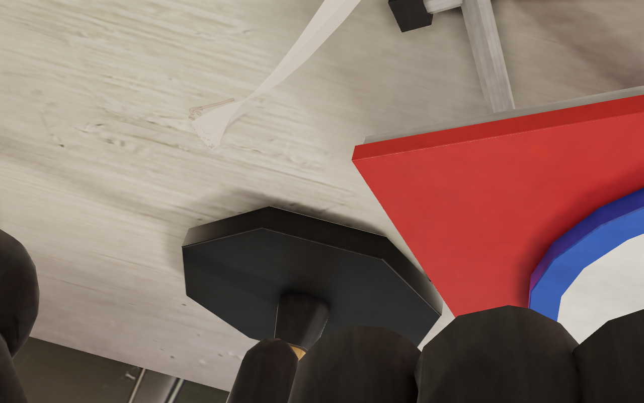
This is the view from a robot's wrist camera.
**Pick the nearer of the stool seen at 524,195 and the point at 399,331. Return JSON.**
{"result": "stool seen at 524,195"}

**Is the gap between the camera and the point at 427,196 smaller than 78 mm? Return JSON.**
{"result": false}

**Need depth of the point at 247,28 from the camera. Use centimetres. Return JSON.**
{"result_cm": 22.4}

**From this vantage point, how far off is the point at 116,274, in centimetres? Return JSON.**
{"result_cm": 42.3}

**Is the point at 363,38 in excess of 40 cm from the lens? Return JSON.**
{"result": false}

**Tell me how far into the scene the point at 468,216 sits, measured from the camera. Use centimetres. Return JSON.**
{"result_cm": 15.8}

